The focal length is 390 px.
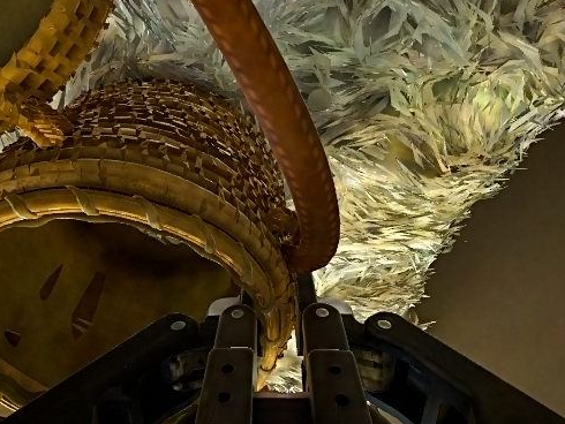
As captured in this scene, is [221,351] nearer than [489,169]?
Yes

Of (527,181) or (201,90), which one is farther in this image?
(527,181)

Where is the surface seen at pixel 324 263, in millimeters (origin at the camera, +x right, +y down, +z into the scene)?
(15, 18, 137)

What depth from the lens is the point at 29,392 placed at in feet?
0.498

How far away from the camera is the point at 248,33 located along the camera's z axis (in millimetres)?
92

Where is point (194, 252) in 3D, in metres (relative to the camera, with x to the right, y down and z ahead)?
(-0.056, 0.026, 0.247)

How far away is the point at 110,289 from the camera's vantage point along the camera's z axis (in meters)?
0.224

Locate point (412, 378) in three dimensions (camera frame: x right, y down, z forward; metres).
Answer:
(0.040, 0.051, 0.121)

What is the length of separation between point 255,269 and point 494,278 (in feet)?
0.999

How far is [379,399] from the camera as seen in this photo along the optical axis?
0.121 m

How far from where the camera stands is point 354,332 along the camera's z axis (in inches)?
4.93

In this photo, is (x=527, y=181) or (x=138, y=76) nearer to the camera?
(x=138, y=76)

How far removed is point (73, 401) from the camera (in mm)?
90

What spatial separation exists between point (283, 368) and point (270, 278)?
217 mm

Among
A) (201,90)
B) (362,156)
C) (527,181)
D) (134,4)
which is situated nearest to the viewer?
(134,4)

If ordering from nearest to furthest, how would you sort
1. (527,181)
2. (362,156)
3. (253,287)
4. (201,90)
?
(253,287) → (201,90) → (362,156) → (527,181)

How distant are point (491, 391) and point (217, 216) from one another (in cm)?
8.5

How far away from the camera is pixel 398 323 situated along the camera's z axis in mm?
121

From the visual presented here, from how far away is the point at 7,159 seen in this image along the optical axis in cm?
11.9

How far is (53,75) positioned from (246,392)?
103mm

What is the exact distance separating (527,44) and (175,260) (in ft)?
0.722

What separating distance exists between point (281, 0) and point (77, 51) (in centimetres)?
9.2

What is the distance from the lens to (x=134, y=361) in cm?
10.5
